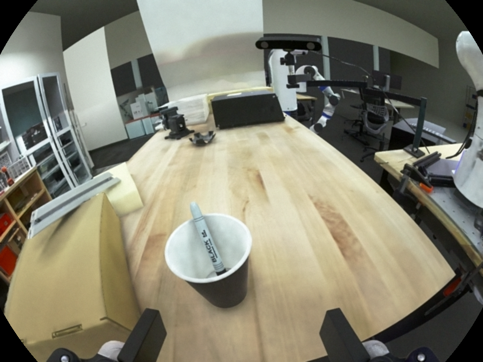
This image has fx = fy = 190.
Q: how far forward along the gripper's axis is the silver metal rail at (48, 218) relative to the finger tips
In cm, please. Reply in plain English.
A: Measured along the approach axis, the fingertips are short of the silver metal rail at (48, 218) by 12.1 cm.
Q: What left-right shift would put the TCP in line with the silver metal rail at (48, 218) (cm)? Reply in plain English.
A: The side offset from the fingertips to the silver metal rail at (48, 218) works out to 35.5 cm left.
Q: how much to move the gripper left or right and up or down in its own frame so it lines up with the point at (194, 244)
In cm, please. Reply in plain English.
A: The in-plane displacement from the gripper axis to the point at (194, 244) amounts to 5.9 cm left and 1.8 cm down.
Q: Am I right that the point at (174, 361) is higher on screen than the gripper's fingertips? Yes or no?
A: No.
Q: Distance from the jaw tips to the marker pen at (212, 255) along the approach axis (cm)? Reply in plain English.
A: In the pointing direction, the distance still to close between the jaws and the marker pen at (212, 255) is 10.9 cm.
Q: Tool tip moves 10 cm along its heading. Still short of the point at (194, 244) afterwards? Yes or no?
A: Yes
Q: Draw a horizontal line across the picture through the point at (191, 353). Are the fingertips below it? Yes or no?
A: No.
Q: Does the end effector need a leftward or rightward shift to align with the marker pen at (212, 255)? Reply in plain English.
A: Relative to the gripper, the marker pen at (212, 255) is on the left.
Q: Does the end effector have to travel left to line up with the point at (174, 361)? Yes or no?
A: Yes
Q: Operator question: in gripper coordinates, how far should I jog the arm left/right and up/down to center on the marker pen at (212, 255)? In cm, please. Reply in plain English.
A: In the tool frame, pointing the fingers straight at the marker pen at (212, 255) calls for a shift of 3.4 cm left and 2.2 cm down.
